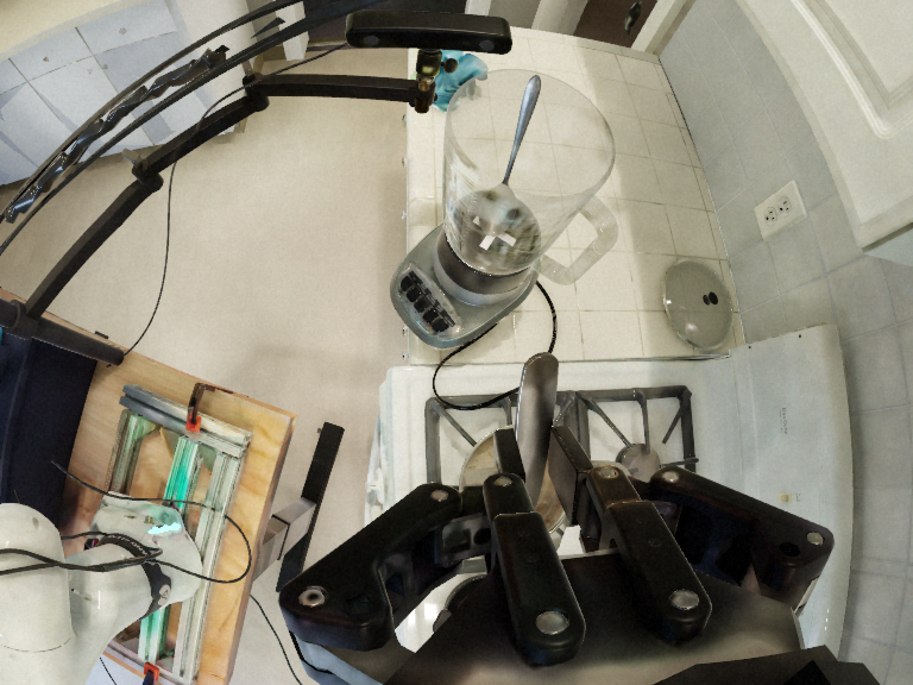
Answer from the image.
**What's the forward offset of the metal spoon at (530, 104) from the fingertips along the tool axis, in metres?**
0.240

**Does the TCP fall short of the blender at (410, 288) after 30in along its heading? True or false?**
False.

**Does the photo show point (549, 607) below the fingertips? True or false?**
True.

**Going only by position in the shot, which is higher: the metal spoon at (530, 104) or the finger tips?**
The metal spoon at (530, 104).

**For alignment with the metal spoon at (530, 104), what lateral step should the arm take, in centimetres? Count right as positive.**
4.0

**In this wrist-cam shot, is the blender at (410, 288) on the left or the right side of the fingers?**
left

